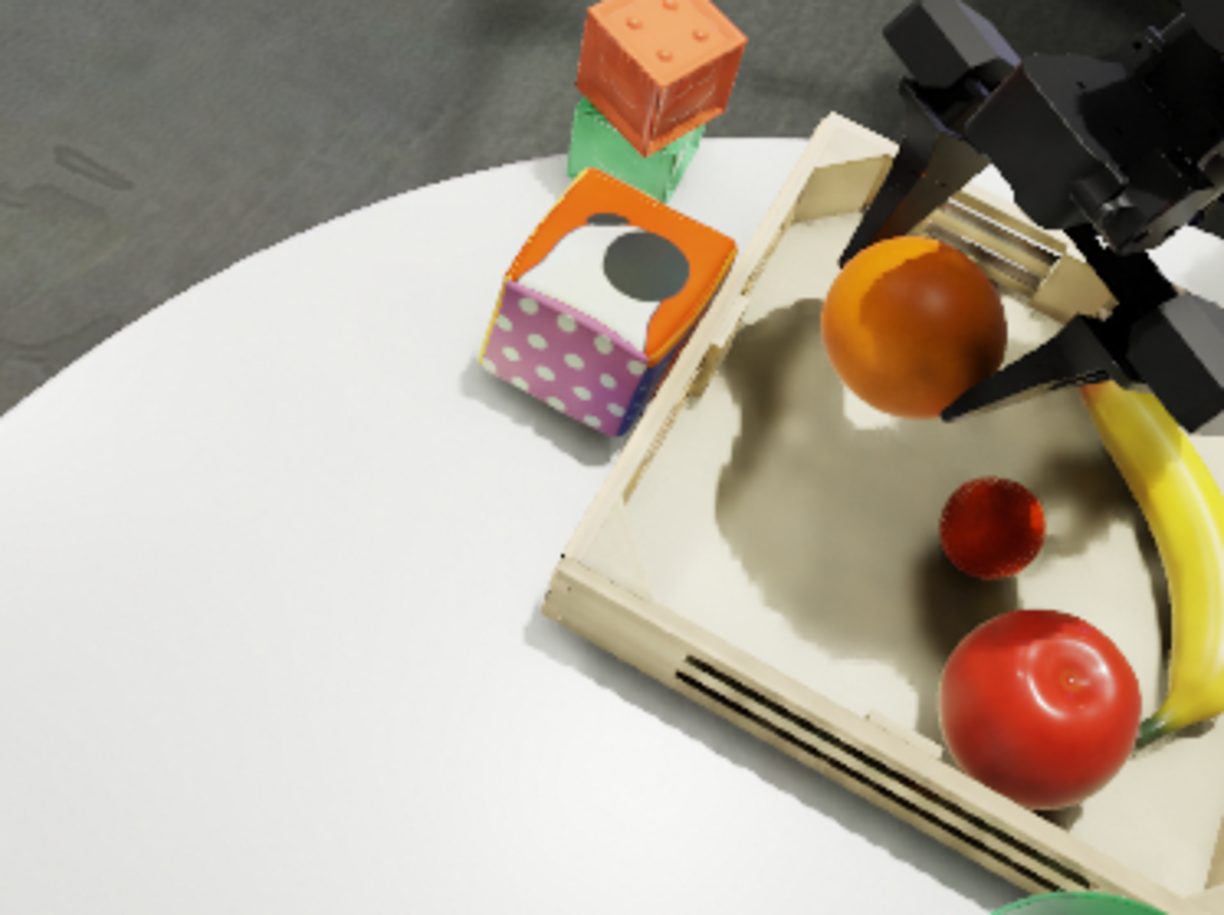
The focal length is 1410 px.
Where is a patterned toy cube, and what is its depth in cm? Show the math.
Pixel: (569, 286)
Edge pixels: (546, 402), (657, 200)
Size in the image = √((657 - 546)² + (402 - 200)²) = 230 px
Actual size ≈ 10.5 cm
Distance from the camera = focal length × actual size / size in the image = 1410 × 10.5 / 230 = 64.4 cm
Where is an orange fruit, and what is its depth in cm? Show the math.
Pixel: (917, 306)
Edge pixels: (840, 380), (980, 271)
Size in the image = √((980 - 840)² + (380 - 271)²) = 177 px
Actual size ≈ 6.6 cm
Distance from the camera = focal length × actual size / size in the image = 1410 × 6.6 / 177 = 52.6 cm
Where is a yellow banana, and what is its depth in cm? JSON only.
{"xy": [1215, 621], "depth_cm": 60.3}
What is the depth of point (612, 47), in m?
0.65
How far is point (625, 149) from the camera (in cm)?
69.3
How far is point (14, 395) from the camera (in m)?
1.41
